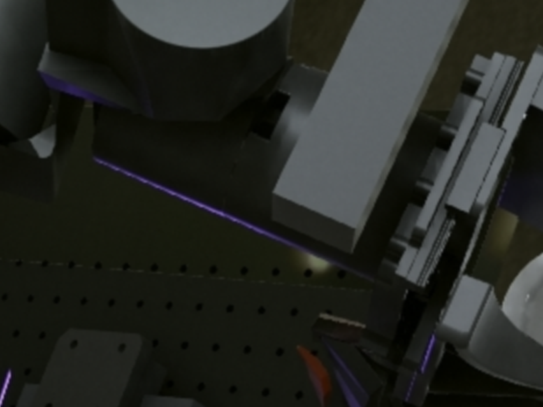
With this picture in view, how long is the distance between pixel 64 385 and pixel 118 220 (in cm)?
18.8

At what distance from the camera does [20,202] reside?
1.407m

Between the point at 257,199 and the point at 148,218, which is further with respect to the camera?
the point at 148,218

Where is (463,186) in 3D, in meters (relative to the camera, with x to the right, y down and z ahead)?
(0.058, -0.005, 0.612)

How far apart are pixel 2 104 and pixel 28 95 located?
1.2 cm

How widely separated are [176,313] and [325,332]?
0.128 meters

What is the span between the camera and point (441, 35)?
57.4cm

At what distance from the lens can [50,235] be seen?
1.368 meters

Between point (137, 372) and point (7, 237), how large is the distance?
28.1 centimetres

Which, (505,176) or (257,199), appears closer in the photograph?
(257,199)

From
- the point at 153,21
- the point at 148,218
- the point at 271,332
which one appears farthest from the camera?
the point at 148,218

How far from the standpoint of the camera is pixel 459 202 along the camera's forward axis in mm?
610

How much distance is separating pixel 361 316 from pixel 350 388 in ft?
0.217

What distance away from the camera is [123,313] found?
1.225 metres

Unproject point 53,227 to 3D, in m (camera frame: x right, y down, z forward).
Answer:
(-0.146, 0.016, 1.371)

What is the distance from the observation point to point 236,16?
0.580m

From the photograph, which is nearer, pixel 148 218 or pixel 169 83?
pixel 169 83

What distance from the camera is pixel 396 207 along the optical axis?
0.634 metres

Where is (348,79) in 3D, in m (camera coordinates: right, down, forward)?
(0.022, -0.035, 0.570)

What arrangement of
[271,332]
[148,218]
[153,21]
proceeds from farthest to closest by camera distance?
[148,218], [271,332], [153,21]

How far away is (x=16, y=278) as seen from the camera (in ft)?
4.281

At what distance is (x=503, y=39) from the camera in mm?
2255

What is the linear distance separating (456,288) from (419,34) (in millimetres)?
79
